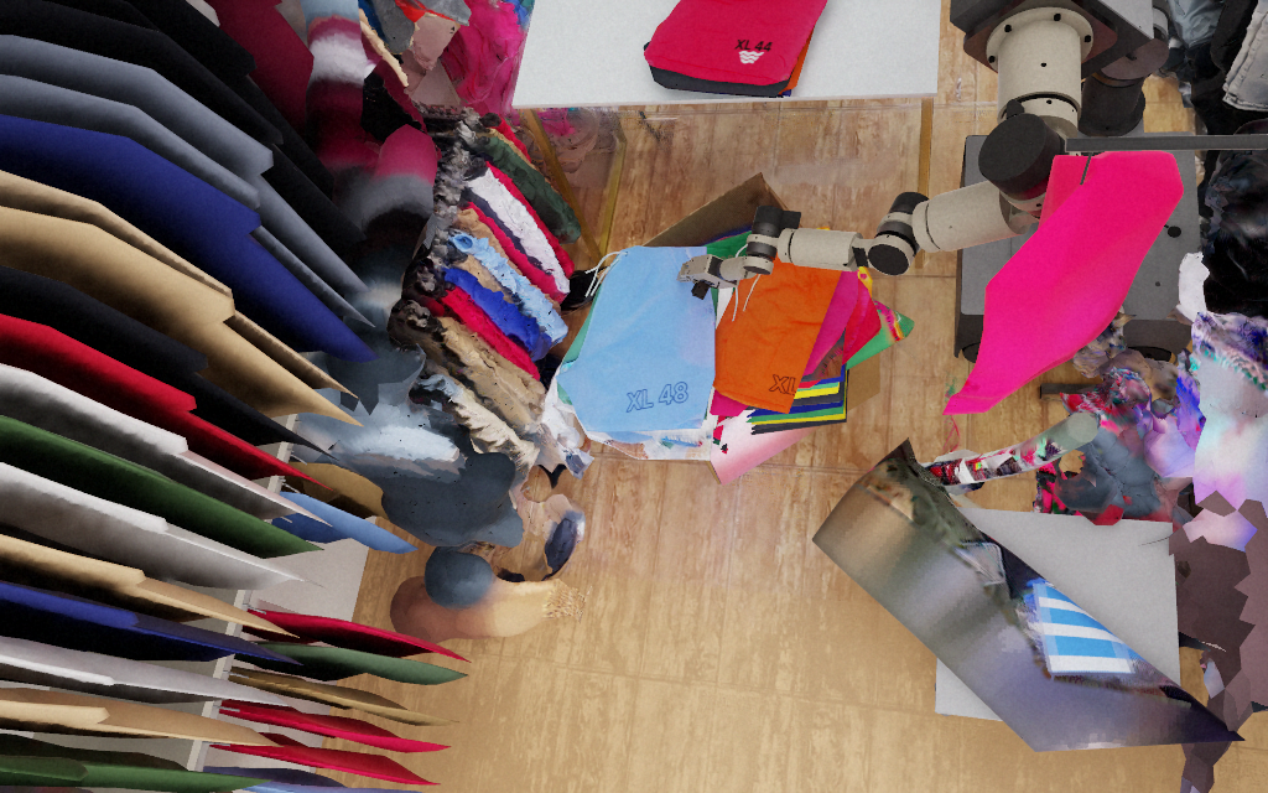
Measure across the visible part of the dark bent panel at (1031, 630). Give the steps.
Physical size ≈ 24.6 cm
Endpoints: (975, 694), (1064, 594)
Apparent size = sqrt((1064 - 975)^2 + (694 - 594)^2) = 134 px
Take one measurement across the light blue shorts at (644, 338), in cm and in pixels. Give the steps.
Physical size ≈ 28.6 cm
Endpoints: (584, 338), (714, 340)
Apparent size = sqrt((714 - 584)^2 + (340 - 338)^2) = 130 px
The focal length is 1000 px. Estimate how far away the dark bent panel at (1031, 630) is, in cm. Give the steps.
Distance = focal length * physical size / apparent size = 1000 * 24.6 / 134 = 183.6 cm
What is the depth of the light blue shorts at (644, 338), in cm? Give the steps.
Distance = focal length * physical size / apparent size = 1000 * 28.6 / 130 = 220.0 cm
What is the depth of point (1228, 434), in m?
1.644
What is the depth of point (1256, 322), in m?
1.651
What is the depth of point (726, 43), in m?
2.119
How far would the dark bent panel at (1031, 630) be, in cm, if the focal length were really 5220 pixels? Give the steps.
Distance = focal length * physical size / apparent size = 5220 * 24.6 / 134 = 958.3 cm
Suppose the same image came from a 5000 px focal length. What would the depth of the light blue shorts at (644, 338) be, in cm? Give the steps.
Distance = focal length * physical size / apparent size = 5000 * 28.6 / 130 = 1100.0 cm
